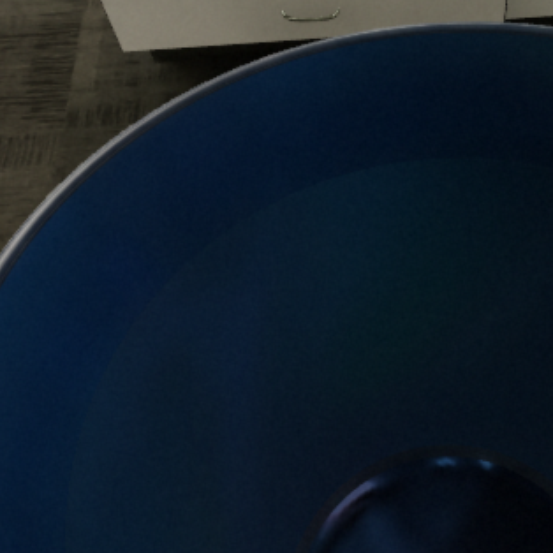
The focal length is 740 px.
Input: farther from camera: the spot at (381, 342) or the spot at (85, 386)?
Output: spot at (381, 342)
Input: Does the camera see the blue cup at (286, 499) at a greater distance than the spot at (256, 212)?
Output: Yep.
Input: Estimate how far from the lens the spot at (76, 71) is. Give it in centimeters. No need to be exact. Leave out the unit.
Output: 175
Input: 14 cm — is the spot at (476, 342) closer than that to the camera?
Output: Yep.
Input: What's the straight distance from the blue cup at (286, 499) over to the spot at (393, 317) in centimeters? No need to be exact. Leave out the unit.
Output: 3
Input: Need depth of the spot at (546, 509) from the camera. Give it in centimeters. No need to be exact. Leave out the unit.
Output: 12
